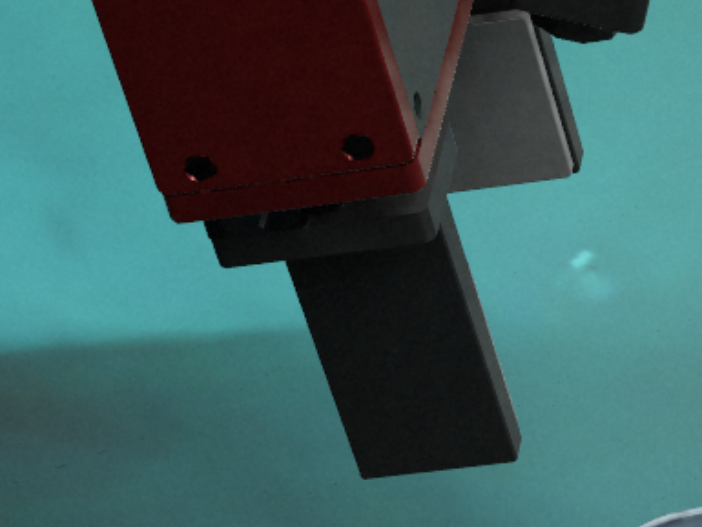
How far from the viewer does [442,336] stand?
87.4cm

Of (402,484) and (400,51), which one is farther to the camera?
(402,484)

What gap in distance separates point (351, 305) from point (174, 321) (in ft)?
0.812

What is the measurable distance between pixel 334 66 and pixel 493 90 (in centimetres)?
13.8

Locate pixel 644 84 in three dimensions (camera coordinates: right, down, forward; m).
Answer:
(0.068, -0.041, 1.182)

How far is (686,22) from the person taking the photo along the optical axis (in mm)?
1201

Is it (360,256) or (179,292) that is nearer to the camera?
(360,256)

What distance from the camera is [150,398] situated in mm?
1096

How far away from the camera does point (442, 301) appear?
0.869 metres

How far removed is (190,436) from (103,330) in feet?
0.140

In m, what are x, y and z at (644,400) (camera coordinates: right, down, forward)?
(0.062, 0.029, 1.088)

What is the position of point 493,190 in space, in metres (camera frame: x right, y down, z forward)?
(0.032, -0.016, 1.151)

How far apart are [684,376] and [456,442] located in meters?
0.213

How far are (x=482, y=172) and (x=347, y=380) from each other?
88 millimetres

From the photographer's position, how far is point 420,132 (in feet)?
2.709

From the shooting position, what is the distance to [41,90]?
1.190 m

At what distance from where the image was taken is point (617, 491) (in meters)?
1.064

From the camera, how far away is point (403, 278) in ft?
2.845

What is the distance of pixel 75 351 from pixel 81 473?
1.65 inches

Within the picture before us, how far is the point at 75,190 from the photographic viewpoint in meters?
1.157
